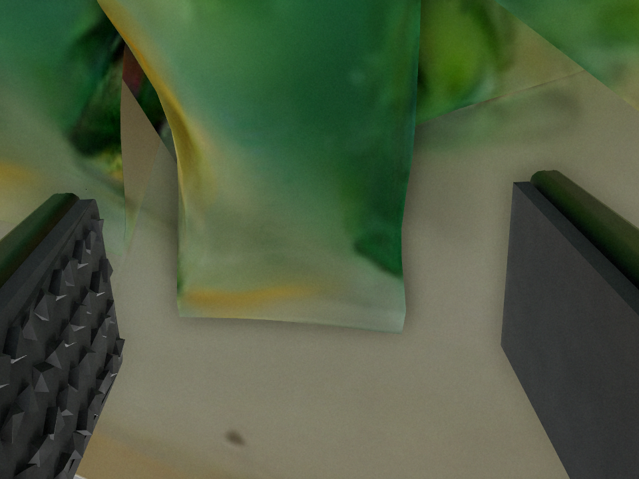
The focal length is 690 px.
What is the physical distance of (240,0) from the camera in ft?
0.271

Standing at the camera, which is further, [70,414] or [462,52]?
[462,52]

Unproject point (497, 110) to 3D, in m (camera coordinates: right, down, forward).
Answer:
(0.027, -0.020, 0.106)

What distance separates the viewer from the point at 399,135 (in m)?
0.093

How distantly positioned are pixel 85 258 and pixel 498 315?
0.071 metres

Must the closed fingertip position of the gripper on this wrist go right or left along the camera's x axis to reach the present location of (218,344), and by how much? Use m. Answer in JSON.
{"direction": "left", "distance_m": 0.018}

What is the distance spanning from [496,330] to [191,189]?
59 millimetres

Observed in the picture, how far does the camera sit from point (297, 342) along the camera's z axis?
0.418 ft

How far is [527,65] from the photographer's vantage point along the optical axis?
4.00 inches

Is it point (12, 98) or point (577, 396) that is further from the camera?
point (12, 98)

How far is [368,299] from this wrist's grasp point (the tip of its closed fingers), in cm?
2.4

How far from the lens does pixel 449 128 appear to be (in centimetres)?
10.8

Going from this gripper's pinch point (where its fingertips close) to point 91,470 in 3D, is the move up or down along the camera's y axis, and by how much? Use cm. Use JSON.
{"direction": "down", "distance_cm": 4.6}

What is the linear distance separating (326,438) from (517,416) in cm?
3.6

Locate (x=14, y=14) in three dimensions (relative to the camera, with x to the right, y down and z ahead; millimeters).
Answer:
(-40, -30, 89)

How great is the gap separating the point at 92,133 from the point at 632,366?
0.280ft

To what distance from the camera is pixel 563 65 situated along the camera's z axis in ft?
0.333

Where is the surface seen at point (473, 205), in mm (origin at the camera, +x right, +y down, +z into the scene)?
(25, -6, 112)

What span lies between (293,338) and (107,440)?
50mm

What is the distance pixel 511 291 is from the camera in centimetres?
9.1

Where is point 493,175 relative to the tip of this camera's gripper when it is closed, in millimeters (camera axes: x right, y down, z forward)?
(29, -15, 17)

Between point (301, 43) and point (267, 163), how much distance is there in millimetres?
16

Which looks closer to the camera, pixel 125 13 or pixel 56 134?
pixel 125 13

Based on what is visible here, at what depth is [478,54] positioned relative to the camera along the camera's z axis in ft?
0.328

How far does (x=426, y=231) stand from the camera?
0.115 metres
